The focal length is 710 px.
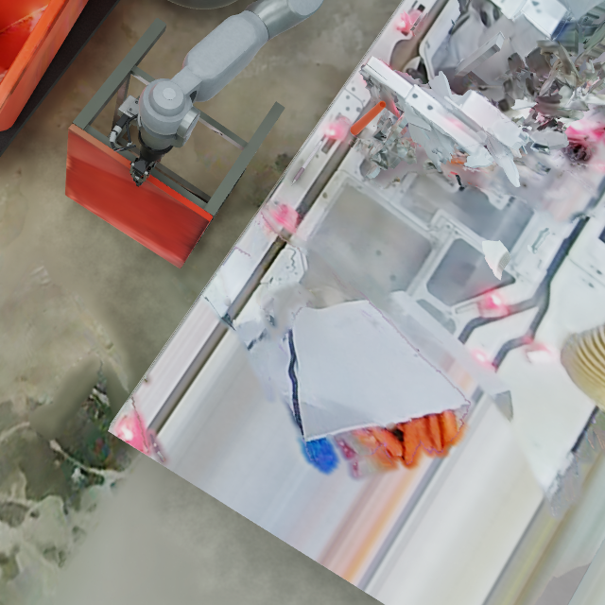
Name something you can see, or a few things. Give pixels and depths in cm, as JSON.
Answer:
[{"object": "stool", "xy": [185, 216], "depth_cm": 156.6}, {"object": "orange rod", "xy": [374, 112], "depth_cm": 159.7}, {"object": "dark platform trolley", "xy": [95, 8], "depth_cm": 184.0}]

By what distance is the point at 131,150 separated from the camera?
74.37 inches

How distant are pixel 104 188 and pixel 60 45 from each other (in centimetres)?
45.2

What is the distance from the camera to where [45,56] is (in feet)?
5.593

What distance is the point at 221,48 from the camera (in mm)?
1276

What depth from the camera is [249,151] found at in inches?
62.93

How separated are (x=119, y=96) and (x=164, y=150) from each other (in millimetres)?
401

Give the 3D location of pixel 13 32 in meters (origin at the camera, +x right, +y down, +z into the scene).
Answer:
(-0.730, -0.682, 1.790)

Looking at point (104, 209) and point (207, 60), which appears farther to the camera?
point (104, 209)

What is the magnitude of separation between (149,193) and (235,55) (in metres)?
0.404

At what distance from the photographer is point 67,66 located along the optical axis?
1.829 m

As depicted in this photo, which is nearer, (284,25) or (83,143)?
(284,25)

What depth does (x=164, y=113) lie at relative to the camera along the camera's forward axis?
1236 mm

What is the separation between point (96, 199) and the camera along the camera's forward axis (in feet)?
5.719

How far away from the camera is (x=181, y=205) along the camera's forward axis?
1.531 meters

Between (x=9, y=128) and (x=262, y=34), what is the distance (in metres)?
0.808

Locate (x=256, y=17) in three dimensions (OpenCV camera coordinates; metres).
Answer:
(-0.086, -0.532, 1.323)

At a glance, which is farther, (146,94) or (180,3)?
(180,3)
